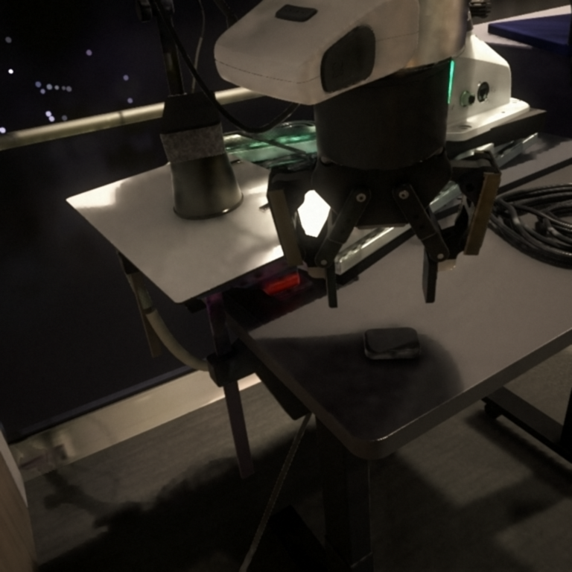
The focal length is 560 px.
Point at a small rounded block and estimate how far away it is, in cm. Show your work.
Pixel: (395, 344)
Opposite edges: (364, 344), (419, 342)
Apparent size = sqrt((419 - 364)^2 + (344 - 342)^2) = 55 px
Actual size ≈ 4.2 cm
Distance from the camera = focal length * actual size / apparent size = 560 * 4.2 / 55 = 42.8 cm
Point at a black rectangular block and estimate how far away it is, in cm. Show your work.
Pixel: (182, 118)
Opposite edges: (159, 132), (220, 121)
Apparent size = sqrt((220 - 159)^2 + (132 - 121)^2) = 62 px
Actual size ≈ 5.3 cm
Distance from the camera = focal length * actual size / apparent size = 560 * 5.3 / 62 = 47.9 cm
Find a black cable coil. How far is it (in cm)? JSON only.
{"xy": [546, 215], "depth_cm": 56.6}
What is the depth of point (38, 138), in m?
1.314
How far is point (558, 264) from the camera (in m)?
0.521
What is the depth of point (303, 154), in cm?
72.5
